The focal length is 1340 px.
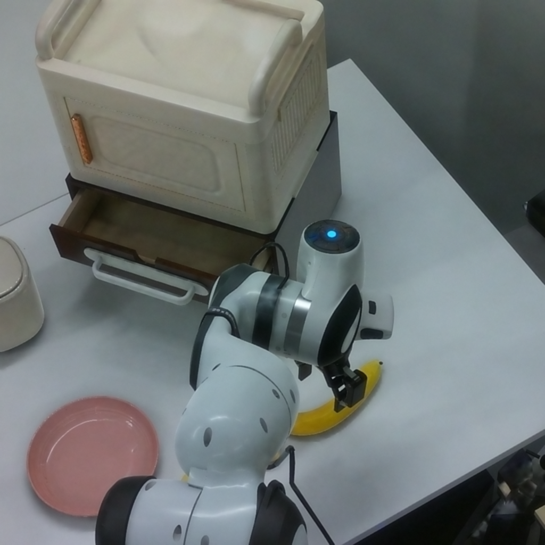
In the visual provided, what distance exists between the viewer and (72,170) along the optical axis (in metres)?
2.03

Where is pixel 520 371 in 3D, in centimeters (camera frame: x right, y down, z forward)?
(37.8, 15.1, 203.7)

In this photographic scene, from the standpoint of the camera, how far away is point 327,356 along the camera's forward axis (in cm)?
164.1

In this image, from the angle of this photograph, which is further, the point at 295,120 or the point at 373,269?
the point at 373,269

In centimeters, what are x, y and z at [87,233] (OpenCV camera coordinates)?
(-29.1, -6.2, 210.4)

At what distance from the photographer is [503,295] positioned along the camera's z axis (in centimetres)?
211.7

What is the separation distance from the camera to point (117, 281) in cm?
199.2

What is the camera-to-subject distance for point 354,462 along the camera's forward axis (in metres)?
1.97

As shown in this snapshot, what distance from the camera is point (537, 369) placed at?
2.04m

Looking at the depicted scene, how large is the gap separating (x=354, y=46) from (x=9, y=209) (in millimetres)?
901

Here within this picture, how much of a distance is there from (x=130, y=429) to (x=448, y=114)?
1117 mm

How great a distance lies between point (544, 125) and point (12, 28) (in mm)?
1047

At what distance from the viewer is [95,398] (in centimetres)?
203.7

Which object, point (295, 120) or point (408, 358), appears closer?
point (295, 120)

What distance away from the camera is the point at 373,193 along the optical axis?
7.393 feet

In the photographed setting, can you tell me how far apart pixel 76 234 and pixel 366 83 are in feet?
2.19

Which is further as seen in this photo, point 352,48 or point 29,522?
point 352,48
